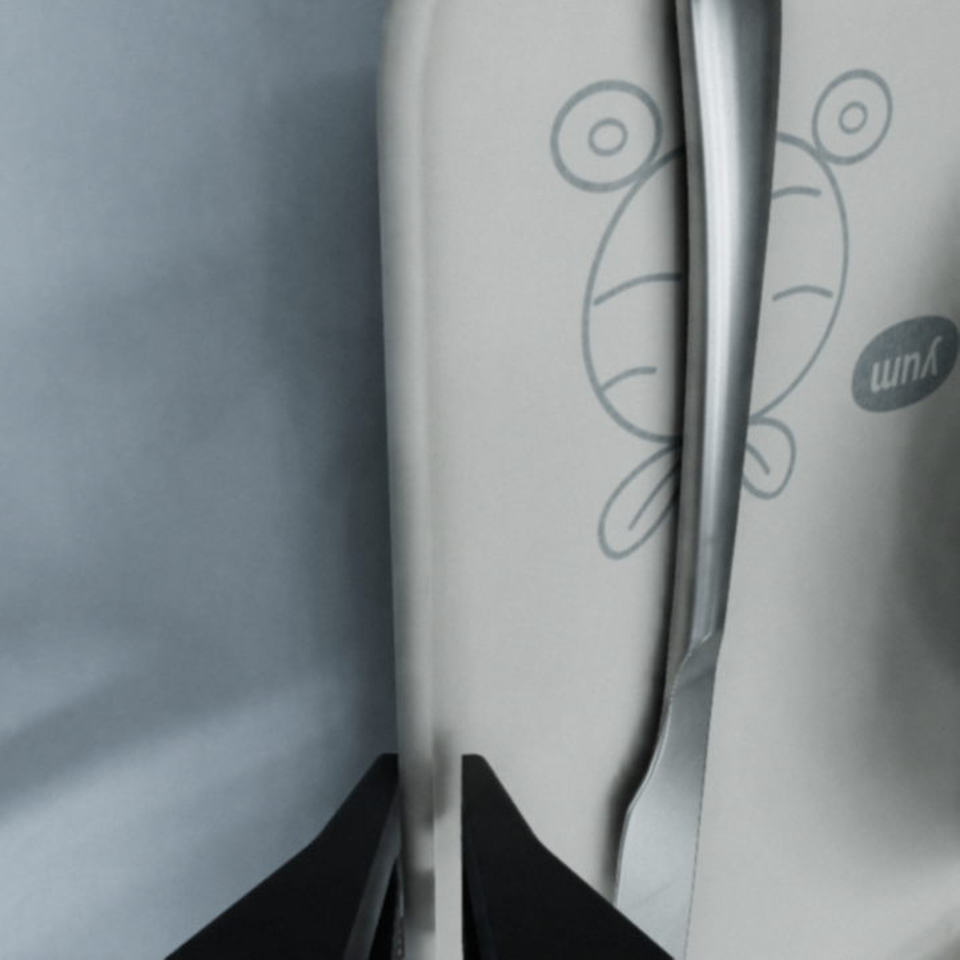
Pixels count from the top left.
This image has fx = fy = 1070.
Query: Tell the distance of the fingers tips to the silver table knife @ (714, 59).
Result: 108 mm
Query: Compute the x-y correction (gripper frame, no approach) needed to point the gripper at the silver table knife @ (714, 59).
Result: 36 mm to the right, 100 mm up
